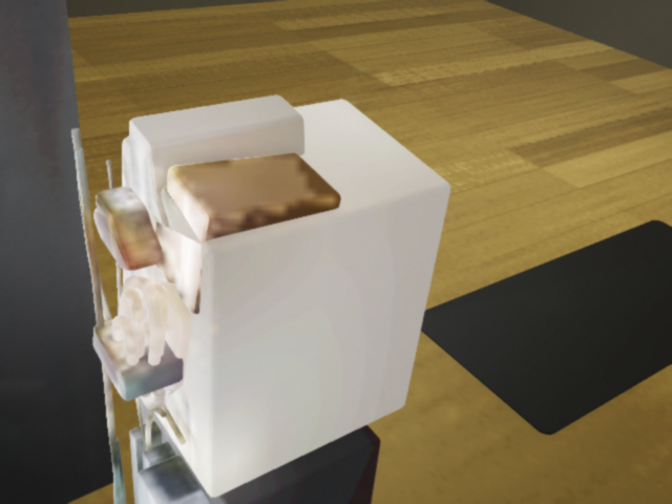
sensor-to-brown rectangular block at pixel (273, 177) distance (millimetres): 480
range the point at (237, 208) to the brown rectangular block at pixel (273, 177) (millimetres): 50
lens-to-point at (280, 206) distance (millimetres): 456
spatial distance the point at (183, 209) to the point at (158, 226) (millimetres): 49
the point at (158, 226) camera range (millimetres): 496
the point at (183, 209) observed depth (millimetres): 455
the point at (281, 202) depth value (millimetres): 458
